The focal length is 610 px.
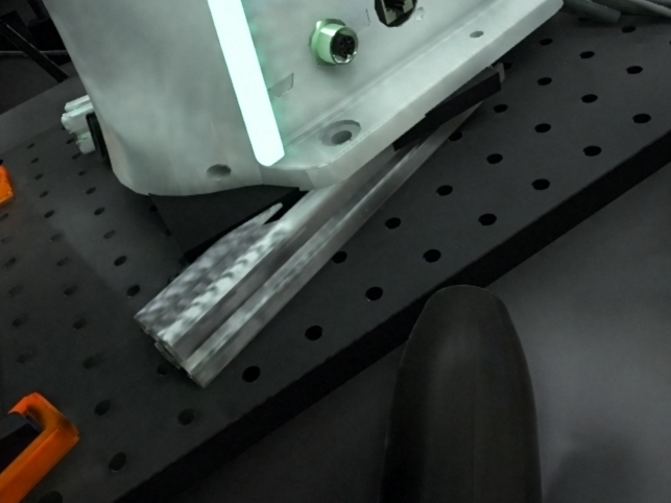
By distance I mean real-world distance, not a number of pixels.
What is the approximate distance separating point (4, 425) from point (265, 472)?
0.088m

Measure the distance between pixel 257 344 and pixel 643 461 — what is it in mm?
121

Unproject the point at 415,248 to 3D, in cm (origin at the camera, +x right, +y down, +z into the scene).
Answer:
(2.9, -0.1, 22.6)

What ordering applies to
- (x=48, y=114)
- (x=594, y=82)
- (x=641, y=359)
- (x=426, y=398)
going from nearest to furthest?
(x=426, y=398)
(x=641, y=359)
(x=594, y=82)
(x=48, y=114)

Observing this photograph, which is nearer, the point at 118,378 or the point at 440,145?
the point at 118,378

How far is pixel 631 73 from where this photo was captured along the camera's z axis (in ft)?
0.879

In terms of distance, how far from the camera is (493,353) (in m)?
0.162

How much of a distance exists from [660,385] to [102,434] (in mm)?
176

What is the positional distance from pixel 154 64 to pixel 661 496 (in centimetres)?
20.4

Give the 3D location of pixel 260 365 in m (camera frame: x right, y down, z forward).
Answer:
(-0.026, 0.039, 0.208)

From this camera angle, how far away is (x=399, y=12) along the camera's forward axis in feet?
0.808

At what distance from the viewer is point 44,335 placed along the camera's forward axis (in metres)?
0.253

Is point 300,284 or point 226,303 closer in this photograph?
point 226,303

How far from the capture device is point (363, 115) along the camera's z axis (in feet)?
0.776

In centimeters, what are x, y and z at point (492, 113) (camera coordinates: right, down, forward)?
(6.9, -6.1, 27.2)

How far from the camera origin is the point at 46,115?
1.559ft

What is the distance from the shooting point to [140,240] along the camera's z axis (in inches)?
11.11

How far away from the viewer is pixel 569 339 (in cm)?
20.0

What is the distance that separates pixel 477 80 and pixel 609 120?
0.054 meters

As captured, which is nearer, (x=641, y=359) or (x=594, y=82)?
(x=641, y=359)

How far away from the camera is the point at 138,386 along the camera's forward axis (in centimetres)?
21.7

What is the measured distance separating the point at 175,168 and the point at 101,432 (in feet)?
0.335

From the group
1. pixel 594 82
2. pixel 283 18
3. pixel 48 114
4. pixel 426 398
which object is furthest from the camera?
pixel 48 114
